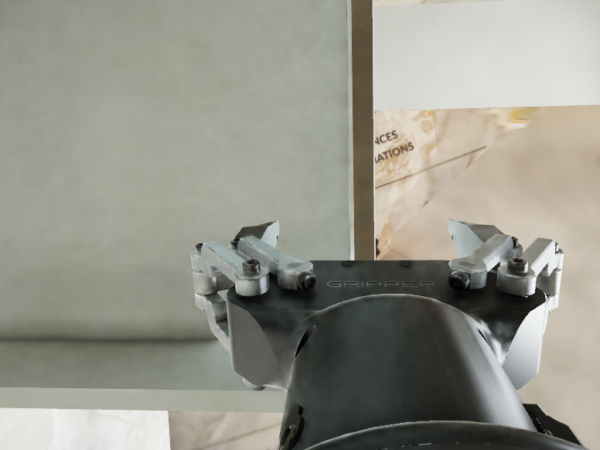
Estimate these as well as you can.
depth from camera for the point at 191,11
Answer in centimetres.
37.3

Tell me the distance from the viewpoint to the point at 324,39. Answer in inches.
14.3

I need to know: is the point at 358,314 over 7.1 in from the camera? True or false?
False.

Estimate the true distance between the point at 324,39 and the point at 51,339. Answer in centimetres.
41.4

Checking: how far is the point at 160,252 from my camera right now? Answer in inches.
16.3

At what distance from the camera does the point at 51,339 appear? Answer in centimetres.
44.1

